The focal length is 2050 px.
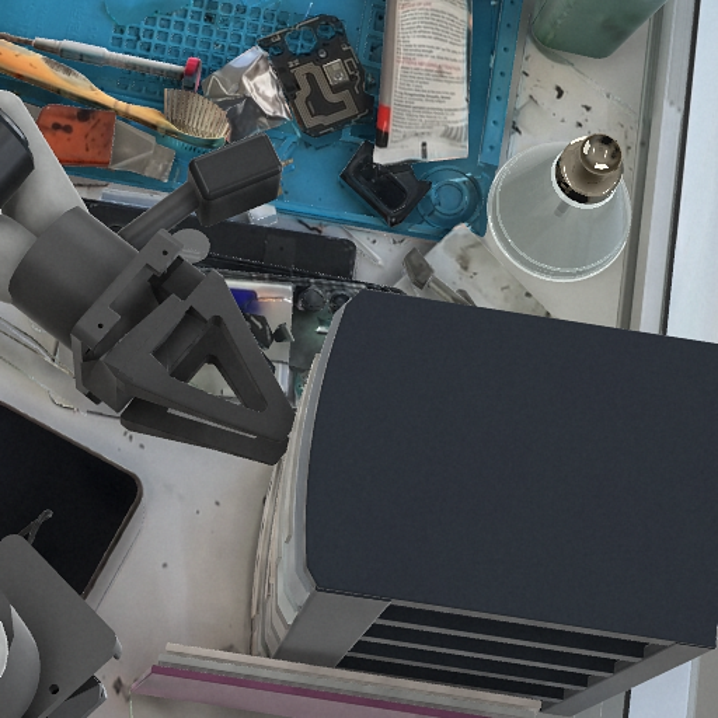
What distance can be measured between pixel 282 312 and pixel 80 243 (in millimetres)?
176

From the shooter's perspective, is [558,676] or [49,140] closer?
[558,676]

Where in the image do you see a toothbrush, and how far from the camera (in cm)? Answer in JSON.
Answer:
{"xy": [31, 69], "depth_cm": 111.8}

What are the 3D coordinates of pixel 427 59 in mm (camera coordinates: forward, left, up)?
(1134, -38, 166)

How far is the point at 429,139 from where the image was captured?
3.729 feet

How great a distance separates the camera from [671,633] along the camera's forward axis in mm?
823

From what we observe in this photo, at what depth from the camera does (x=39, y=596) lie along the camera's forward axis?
0.786 meters

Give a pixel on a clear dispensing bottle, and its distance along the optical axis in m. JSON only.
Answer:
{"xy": [544, 239], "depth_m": 1.103}

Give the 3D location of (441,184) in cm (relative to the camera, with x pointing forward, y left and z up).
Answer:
(113.8, -4.6, 9.7)

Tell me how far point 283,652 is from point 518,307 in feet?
0.832

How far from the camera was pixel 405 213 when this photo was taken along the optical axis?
112.6cm

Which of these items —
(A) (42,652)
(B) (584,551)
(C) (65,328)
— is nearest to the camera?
(A) (42,652)

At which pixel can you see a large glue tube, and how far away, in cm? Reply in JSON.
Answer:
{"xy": [441, 27], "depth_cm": 113.6}

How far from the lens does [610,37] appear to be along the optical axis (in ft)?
3.760

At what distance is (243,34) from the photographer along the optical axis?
3.777ft

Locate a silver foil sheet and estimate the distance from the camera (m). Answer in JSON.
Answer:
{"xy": [254, 87], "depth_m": 1.140}

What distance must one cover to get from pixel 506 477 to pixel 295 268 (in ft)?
1.027

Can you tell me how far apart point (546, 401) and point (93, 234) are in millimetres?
241

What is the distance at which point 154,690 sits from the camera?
1023mm

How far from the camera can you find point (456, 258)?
1125mm

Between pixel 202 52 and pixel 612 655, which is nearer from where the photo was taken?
pixel 612 655
